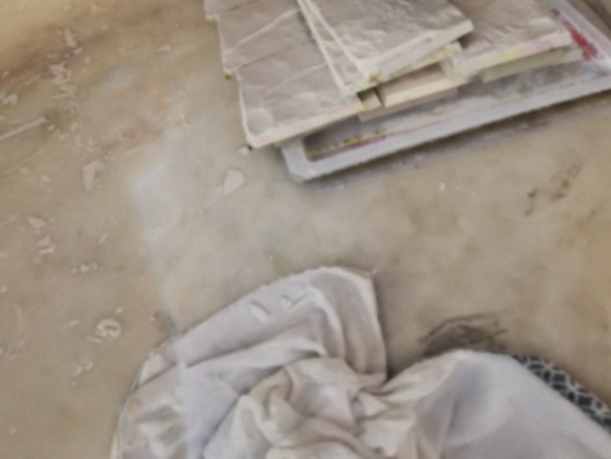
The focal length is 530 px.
(1) Please tell me the depth of the point at column 253, row 407 as seen from the camera.
(1) 65.4cm (2) 34.5cm (3) 124.0cm (4) 235.2cm
Solution: 2
(2) Please tell me the depth of the square tile at column 284, row 98 as seen from the camera.
(1) 46.9cm (2) 24.1cm
Solution: 1
(3) Please tell me the depth of the point at column 263, row 107 as seen from the camera.
(1) 27.5cm (2) 16.1cm (3) 46.9cm
Solution: 3
(4) Please tell me the depth of the point at column 253, row 456 as seen from the camera.
(1) 32.6cm (2) 62.6cm
Solution: 1
(5) Please tell me the depth of the point at column 149, row 430 as seen from the camera.
(1) 36.4cm (2) 52.1cm
Solution: 1
(6) Please tell me the depth of the point at column 521, row 22 as seen from the camera.
(1) 44.6cm (2) 78.4cm (3) 14.4cm (4) 25.3cm
Solution: 1
(7) Looking at this photo, what's the depth of the point at column 342, row 446?
(1) 30.5cm (2) 55.3cm (3) 16.9cm
Solution: 1
(8) How far off is the point at column 316, row 440 from whoever took this picture?
(1) 20.6cm (2) 31.2cm (3) 71.3cm (4) 47.2cm
Solution: 2
